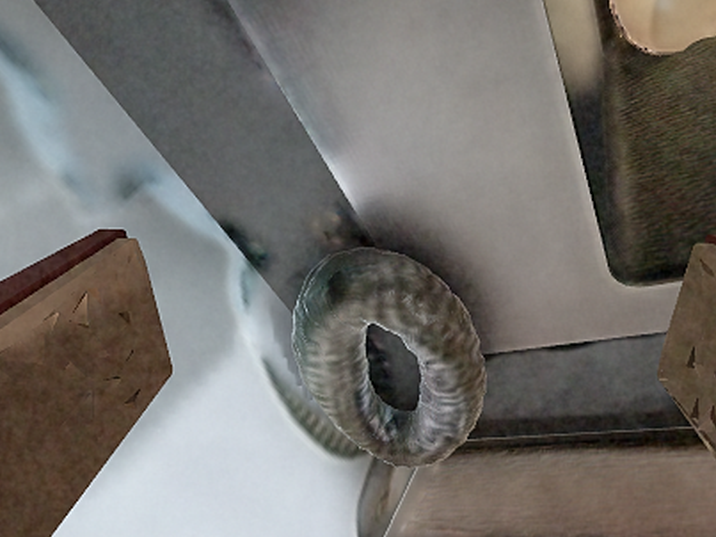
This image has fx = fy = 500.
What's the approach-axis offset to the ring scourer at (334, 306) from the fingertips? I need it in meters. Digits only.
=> 0.078
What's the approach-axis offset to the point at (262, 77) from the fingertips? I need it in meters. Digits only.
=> 0.090
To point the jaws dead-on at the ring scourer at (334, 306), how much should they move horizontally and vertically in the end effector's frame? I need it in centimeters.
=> left: 2.6 / down: 4.0
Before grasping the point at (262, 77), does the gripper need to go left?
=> yes
